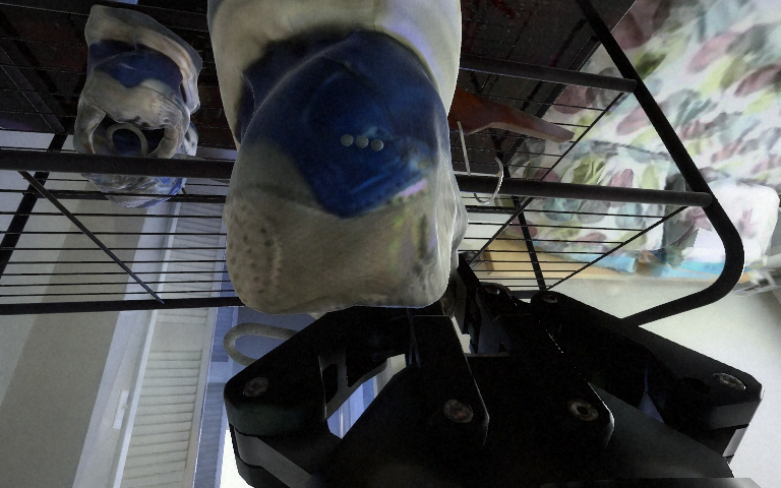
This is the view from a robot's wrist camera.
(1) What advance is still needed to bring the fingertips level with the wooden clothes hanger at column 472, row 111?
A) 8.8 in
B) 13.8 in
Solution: A) 8.8 in
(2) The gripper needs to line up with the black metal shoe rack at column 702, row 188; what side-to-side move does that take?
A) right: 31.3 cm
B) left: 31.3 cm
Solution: A) right: 31.3 cm
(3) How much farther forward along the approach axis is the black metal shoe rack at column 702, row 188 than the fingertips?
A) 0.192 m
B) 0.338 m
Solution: A) 0.192 m
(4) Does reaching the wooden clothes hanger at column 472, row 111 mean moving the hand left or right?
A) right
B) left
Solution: A) right
